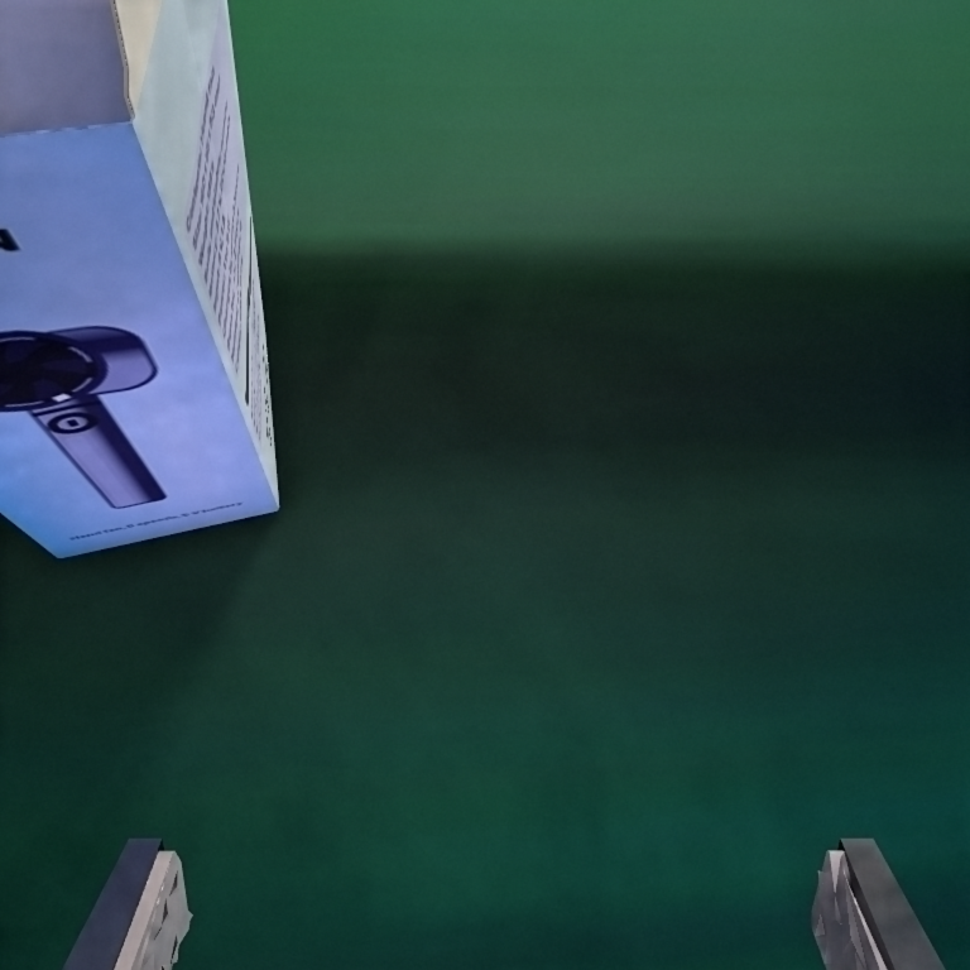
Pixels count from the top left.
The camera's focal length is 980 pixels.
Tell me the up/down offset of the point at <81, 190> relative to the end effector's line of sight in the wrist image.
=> Go 8.4 cm up.
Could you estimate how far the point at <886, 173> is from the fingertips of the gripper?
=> Estimated at 29.7 cm.
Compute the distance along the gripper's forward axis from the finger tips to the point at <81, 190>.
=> The point at <81, 190>: 4.3 cm.
